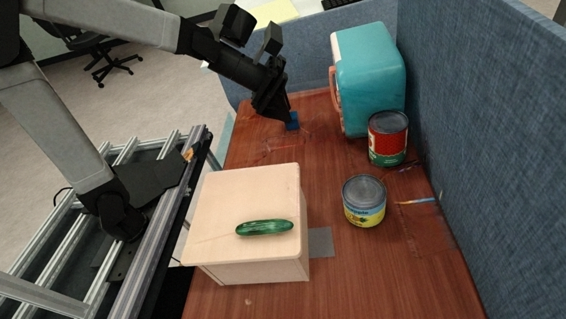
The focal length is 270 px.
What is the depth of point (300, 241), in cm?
31.8
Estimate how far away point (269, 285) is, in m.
0.40
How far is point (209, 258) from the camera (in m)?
0.33
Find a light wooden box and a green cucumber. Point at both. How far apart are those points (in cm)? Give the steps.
Light wooden box: at (208, 250), depth ≈ 34.0 cm
Green cucumber: at (284, 224), depth ≈ 31.9 cm
Offset in the image plane ≈ 10.4 cm
Depth offset = 34.0 - 31.9 = 2.1 cm
Total distance = √(offset in the image plane² + depth offset²) = √(10.4² + 2.1²) = 10.6 cm
